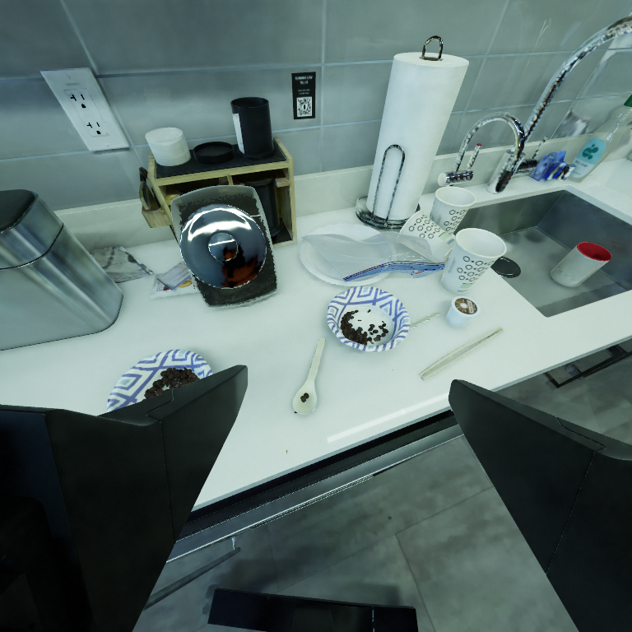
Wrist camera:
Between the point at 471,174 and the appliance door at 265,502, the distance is 0.937 meters.
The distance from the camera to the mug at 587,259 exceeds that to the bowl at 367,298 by 0.214 meters.
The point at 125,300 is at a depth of 0.532 meters.
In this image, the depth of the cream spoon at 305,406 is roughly 0.400 meters.
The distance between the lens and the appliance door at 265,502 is 0.376 meters.
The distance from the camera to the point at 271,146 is 0.505 meters.
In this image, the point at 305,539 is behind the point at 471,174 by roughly 0.218 meters.
